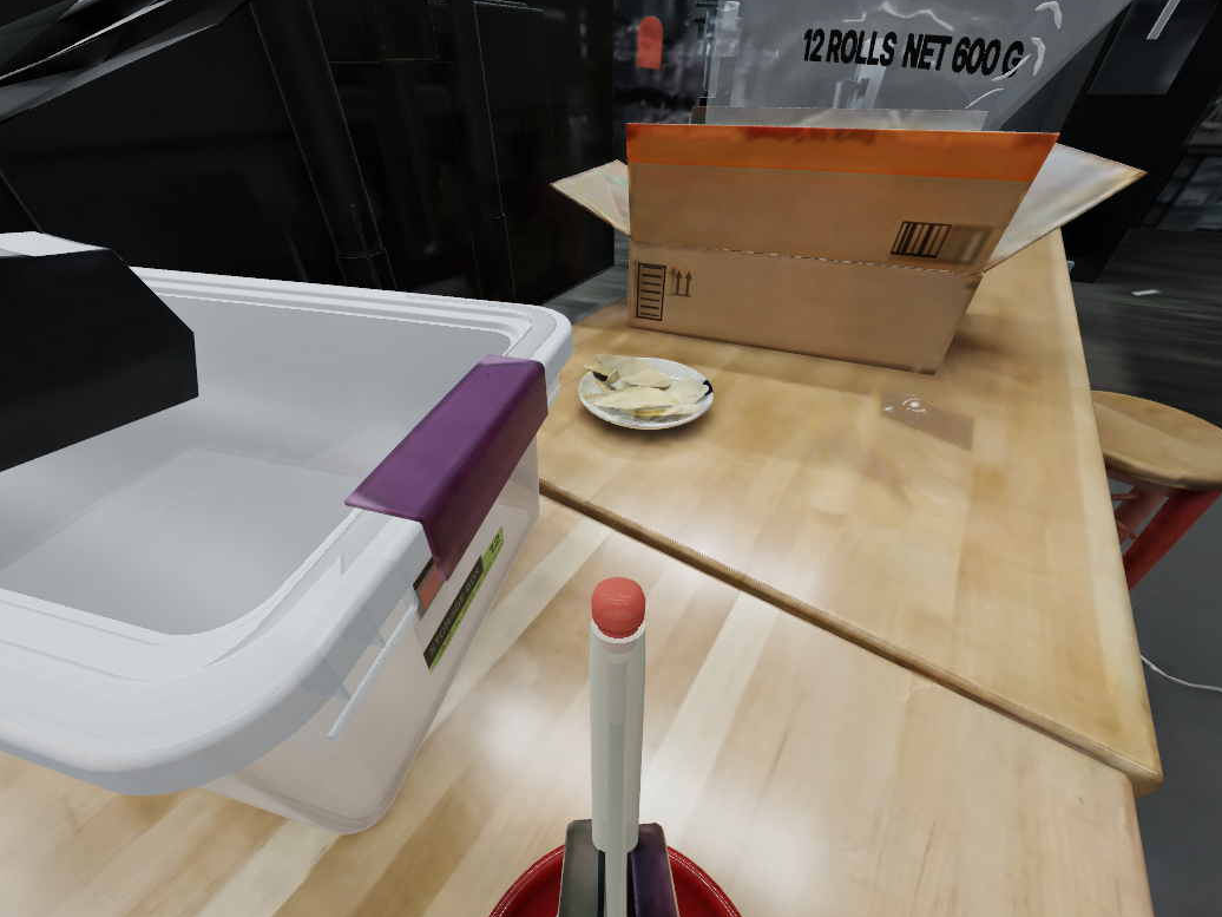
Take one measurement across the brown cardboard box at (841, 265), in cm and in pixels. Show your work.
True size: about 23.8 cm
Edge pixels: (834, 359), (852, 127)
Size in pixels = sqrt((852 - 834)^2 + (359 - 127)^2) = 233 px
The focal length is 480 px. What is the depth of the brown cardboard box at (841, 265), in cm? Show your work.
Depth = focal length * true size / size in pixels = 480 * 23.8 / 233 = 49.0 cm
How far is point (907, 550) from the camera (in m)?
0.357
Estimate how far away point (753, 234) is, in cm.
53.7
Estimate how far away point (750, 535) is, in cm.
36.9
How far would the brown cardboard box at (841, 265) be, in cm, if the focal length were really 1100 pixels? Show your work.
Depth = focal length * true size / size in pixels = 1100 * 23.8 / 233 = 112.4 cm
